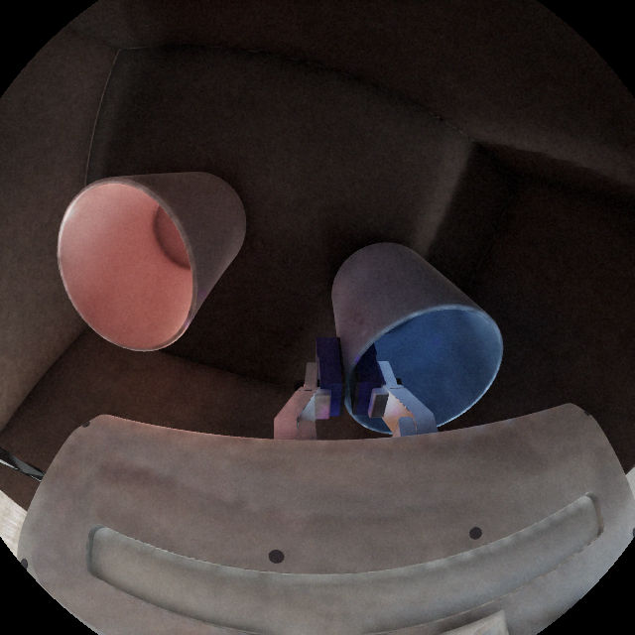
Question: Straight-line distance, pixel (208, 259) to the pink cup seen at (167, 230)?
Answer: 104 mm

Question: Estimate, in the real 3D scene, the distance from pixel (421, 146) to pixel (205, 248).
Answer: 160 mm

Question: Camera distance of the pink cup seen at (167, 230)?
Answer: 171 mm

Question: Say the depth of pixel (105, 366).
Answer: 188 mm

Question: camera to pixel (571, 423) distance pls
Answer: 60 mm

